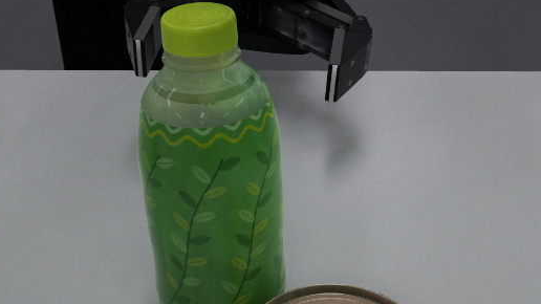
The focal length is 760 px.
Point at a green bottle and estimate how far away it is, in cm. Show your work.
Pixel: (203, 170)
Endpoints: (142, 195), (282, 181)
Span in the image = √((282 − 142)² + (195 − 181)²) = 141 px
Real span ≈ 5.9 cm
Distance from the camera = focal length × real span / span in the image = 760 × 5.9 / 141 = 31.8 cm
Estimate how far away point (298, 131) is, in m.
0.517
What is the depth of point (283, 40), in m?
0.492
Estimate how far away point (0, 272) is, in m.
0.398
